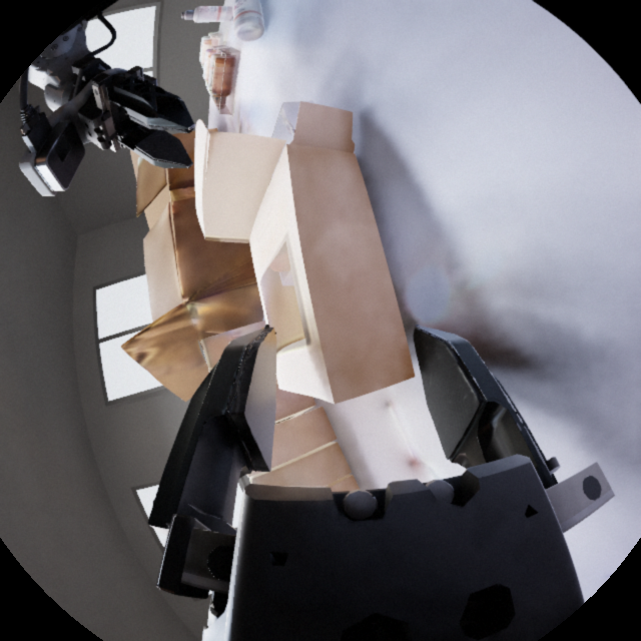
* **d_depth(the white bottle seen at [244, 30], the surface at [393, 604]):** 11.6 centimetres
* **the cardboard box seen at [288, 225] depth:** 9.7 centimetres
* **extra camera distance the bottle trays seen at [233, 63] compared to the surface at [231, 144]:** 11.0 centimetres
